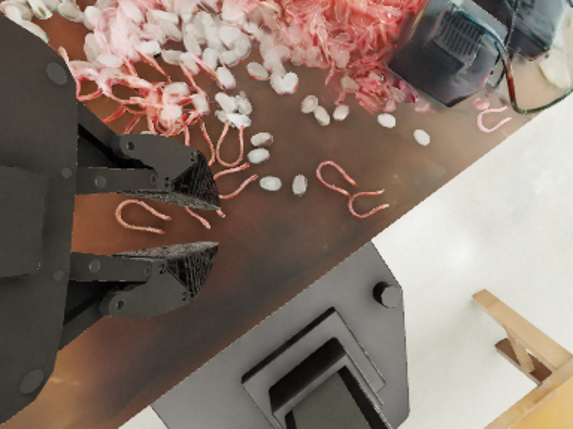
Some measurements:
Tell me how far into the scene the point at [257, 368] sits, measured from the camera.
It's 616 mm away.
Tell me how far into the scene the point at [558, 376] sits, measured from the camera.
It's 589 mm away.
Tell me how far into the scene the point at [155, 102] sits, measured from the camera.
It's 233 mm away.
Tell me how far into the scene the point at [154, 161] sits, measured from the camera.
It's 124 mm away.
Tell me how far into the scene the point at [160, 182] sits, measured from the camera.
It's 128 mm away.
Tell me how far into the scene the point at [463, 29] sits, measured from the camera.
It's 218 mm away.
